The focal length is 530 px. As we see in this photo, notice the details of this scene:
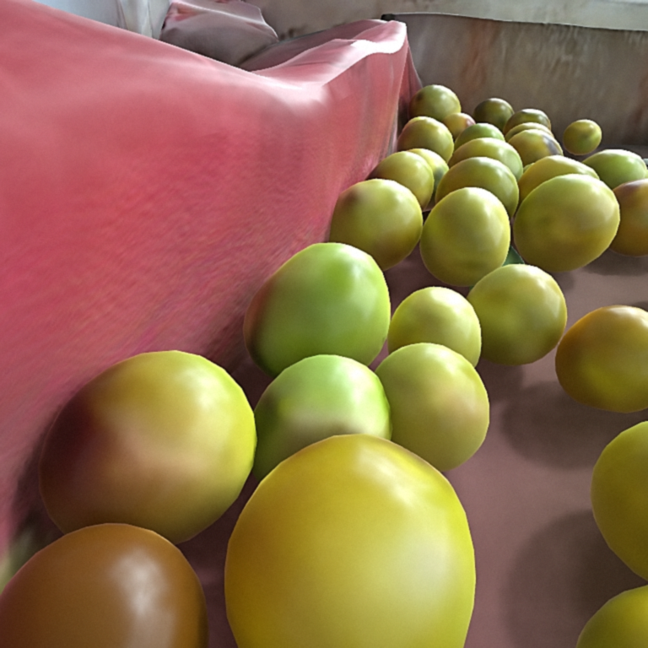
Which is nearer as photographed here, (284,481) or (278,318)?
(284,481)

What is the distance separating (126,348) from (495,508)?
0.338 ft

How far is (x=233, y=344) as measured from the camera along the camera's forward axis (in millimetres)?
175

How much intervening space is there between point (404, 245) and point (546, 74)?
356 mm

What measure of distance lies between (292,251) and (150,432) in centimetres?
10.0

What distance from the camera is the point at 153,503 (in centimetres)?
10.2

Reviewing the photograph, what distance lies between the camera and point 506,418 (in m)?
0.167

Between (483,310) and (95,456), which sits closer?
(95,456)

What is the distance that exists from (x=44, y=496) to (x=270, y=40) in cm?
41.6

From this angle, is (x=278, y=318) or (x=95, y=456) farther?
(x=278, y=318)

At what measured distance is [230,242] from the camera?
0.492ft

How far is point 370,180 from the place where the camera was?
0.216m

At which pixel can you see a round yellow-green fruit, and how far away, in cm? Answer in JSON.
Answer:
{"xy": [429, 397], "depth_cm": 12.8}

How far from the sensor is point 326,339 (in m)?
0.145

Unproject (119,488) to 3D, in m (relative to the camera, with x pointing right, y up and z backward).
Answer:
(-0.039, -0.032, -0.101)

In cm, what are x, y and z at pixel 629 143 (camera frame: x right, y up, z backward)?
(29.5, 17.5, -51.2)

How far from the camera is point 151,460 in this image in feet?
0.335

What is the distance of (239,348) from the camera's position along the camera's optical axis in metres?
0.178
